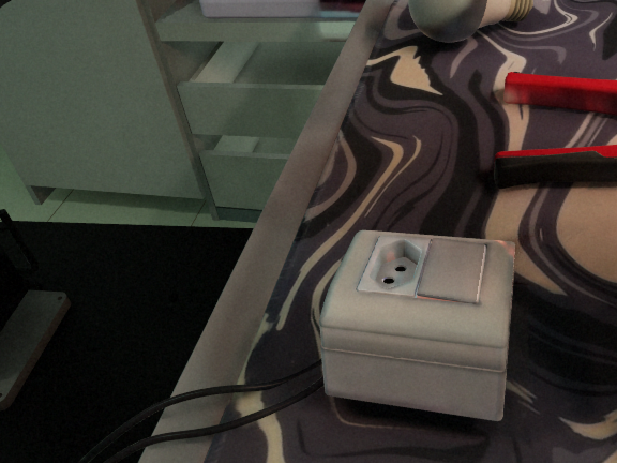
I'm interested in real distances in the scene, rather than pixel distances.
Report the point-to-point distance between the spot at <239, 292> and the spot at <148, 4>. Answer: Around 99.7 centimeters.
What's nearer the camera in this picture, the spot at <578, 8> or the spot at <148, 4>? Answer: It looks like the spot at <578, 8> is nearer.
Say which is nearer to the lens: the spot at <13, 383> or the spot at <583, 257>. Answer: The spot at <583, 257>.
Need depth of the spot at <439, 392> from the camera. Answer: Its depth is about 23.9 centimeters.
